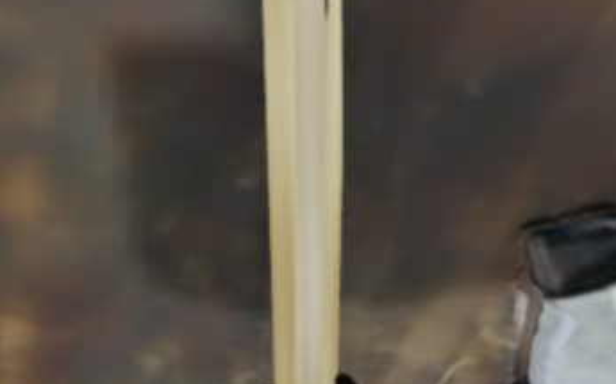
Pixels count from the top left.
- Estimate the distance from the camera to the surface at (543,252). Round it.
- roughly 0.14 meters
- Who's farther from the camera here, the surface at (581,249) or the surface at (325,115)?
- the surface at (581,249)
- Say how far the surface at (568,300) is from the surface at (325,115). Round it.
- roughly 0.09 meters
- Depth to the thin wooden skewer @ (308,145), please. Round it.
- roughly 0.08 meters
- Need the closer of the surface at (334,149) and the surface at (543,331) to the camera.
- the surface at (334,149)
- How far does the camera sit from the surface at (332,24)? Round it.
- roughly 0.07 meters
